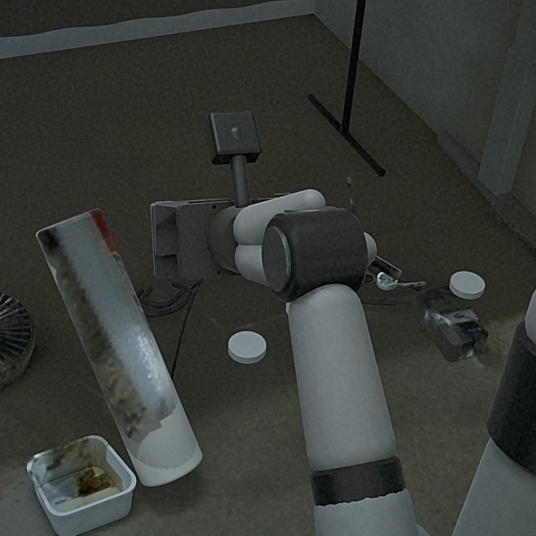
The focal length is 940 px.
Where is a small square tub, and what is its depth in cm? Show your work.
Location: (95, 477)
Endpoints: (39, 501), (128, 467)
Apparent size = sqrt((128 - 39)^2 + (501 - 467)^2) = 95 px
Physical size: about 14.5 cm
Depth = focal length * physical size / apparent size = 940 * 14.5 / 95 = 143.5 cm
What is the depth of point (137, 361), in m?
1.45
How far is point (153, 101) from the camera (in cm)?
255.3
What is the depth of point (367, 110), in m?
2.60
